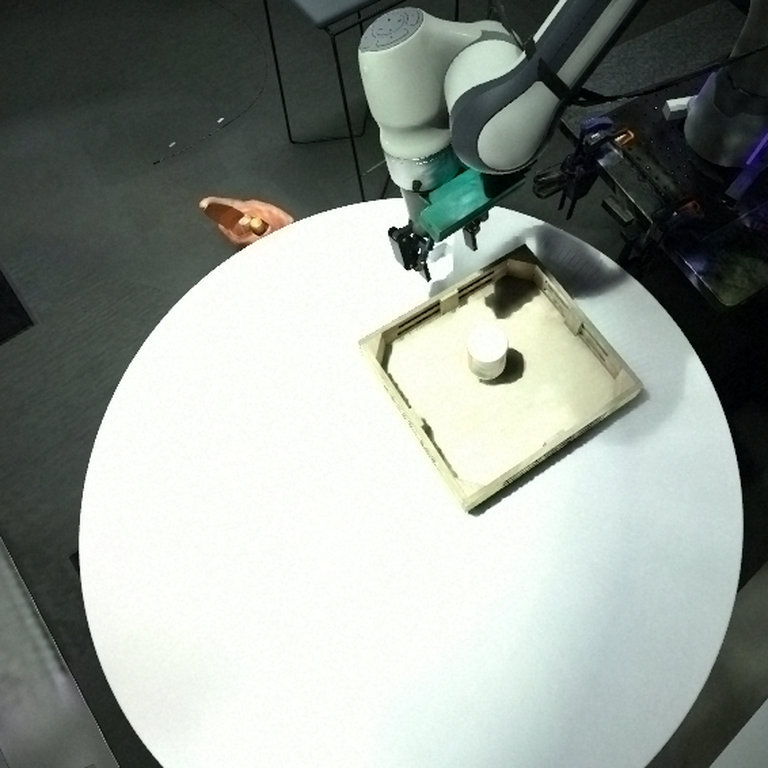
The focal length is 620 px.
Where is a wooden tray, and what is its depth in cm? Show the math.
Pixel: (457, 424)
Endpoints: (409, 428), (583, 312)
Apparent size = √((583 − 409)² + (428 − 312)²) = 209 px
True size ≈ 30.1 cm
Depth = focal length × true size ÷ apparent size = 620 × 30.1 ÷ 209 = 89.3 cm
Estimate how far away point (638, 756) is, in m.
0.716
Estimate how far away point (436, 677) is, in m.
0.751
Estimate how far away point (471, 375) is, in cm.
91.1
